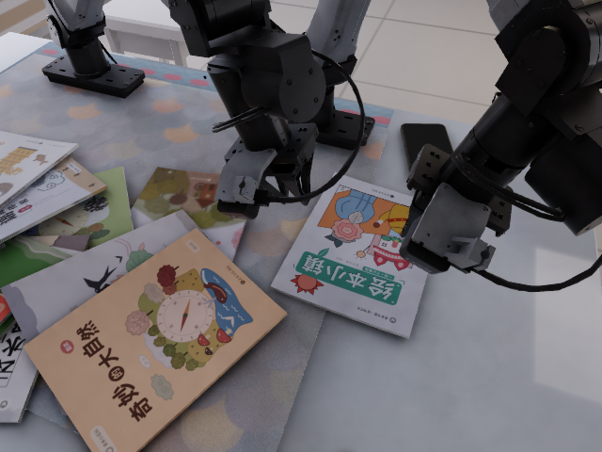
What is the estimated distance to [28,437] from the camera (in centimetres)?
41.3

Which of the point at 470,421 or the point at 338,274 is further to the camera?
the point at 338,274

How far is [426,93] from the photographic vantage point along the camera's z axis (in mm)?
2125

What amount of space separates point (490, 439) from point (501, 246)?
0.254 meters

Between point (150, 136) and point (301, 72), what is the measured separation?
0.441 m

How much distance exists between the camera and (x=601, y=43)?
252 mm

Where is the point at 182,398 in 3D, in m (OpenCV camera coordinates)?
(-0.121, 0.175, 0.424)

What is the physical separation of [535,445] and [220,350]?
329 mm

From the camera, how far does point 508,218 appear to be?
15.68 inches

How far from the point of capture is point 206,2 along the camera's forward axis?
36.0cm

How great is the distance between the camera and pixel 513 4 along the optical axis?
283mm

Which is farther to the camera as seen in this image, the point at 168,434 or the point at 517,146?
the point at 168,434

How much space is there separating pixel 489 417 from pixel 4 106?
92.7cm

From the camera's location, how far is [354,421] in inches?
16.57

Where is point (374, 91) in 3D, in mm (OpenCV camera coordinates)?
(378, -686, 2140)

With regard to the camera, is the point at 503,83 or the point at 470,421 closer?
the point at 503,83

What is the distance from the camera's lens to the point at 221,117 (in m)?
0.757
